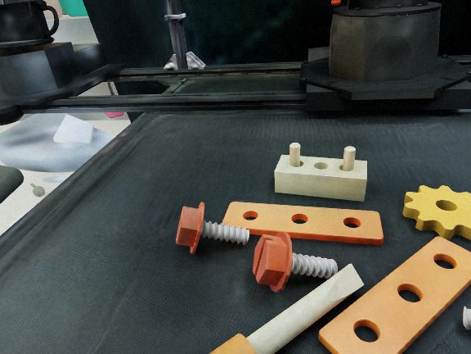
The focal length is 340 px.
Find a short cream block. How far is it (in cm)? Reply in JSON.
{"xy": [287, 175], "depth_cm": 27.1}
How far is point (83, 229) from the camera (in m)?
0.26
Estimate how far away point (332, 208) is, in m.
0.25
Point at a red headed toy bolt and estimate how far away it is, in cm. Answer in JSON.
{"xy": [268, 252], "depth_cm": 18.1}
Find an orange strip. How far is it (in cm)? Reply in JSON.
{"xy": [409, 322], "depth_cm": 16.7}
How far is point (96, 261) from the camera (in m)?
0.23
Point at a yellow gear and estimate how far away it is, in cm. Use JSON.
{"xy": [427, 209], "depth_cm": 23.5}
